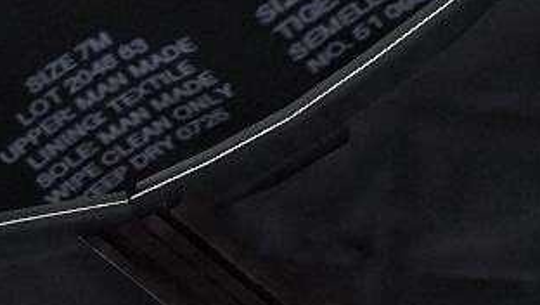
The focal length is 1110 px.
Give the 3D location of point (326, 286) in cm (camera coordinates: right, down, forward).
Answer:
(0.5, 1.1, 9.2)

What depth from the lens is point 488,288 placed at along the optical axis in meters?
0.095

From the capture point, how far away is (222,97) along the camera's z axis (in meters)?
0.142

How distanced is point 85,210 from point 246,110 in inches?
2.32

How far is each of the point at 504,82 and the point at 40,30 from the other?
72 mm

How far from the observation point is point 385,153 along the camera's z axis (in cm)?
8.3

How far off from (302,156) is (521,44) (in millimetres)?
18

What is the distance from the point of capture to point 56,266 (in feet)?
0.289

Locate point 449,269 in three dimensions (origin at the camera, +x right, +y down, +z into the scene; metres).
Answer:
(0.015, 0.010, 0.092)

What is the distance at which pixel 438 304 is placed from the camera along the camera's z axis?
0.311ft

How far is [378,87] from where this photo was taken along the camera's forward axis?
8.0cm

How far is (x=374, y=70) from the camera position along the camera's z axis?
79 mm

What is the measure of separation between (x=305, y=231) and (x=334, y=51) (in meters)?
0.056

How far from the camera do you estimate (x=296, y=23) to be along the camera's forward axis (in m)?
0.136

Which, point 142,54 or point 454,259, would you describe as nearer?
point 454,259

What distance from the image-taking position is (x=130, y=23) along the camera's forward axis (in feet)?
0.444

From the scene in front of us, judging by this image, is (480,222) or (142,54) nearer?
(480,222)

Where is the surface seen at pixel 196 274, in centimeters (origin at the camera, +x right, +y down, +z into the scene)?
(-0.6, 1.0, 9.1)

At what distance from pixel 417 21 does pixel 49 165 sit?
0.258 feet

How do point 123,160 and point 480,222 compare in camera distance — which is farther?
point 123,160

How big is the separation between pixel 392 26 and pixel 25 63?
0.046m
